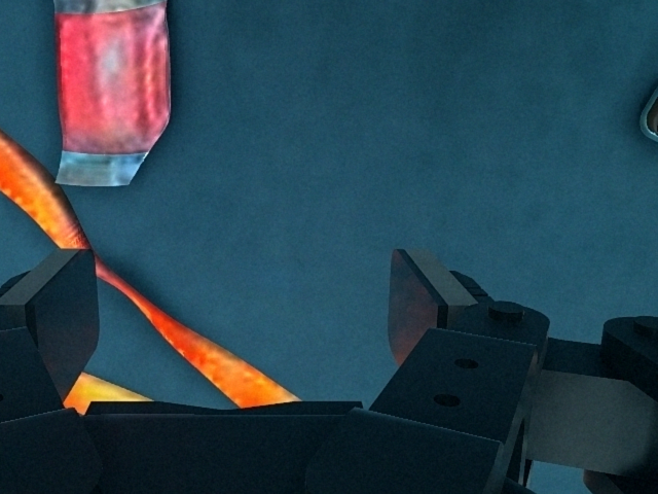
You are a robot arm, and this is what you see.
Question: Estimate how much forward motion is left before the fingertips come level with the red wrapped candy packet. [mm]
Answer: 91

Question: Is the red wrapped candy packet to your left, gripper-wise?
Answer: Yes.

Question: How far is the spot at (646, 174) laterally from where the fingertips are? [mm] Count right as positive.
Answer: 140

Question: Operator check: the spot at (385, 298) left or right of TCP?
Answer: right

